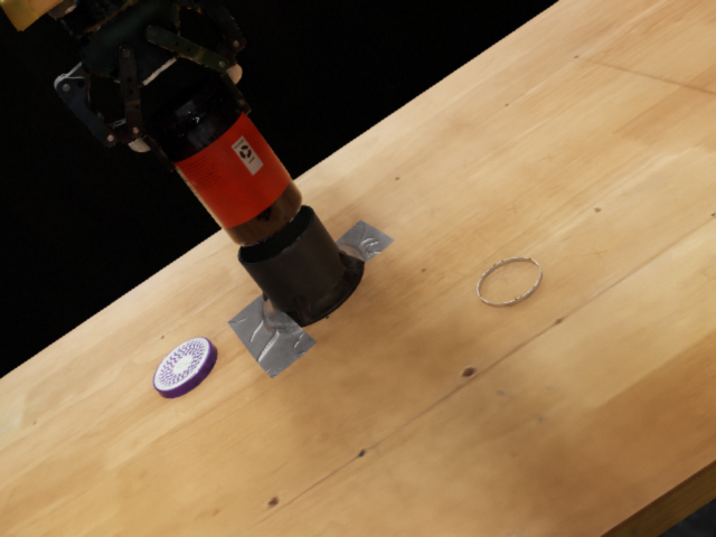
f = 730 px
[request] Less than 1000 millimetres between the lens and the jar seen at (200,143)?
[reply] Yes
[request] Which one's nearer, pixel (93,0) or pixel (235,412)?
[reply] Pixel (93,0)
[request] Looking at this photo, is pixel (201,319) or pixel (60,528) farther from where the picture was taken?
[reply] Pixel (201,319)
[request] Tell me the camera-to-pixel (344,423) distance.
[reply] Roughly 519 millimetres
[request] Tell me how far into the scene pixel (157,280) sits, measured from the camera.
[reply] Roughly 854 millimetres
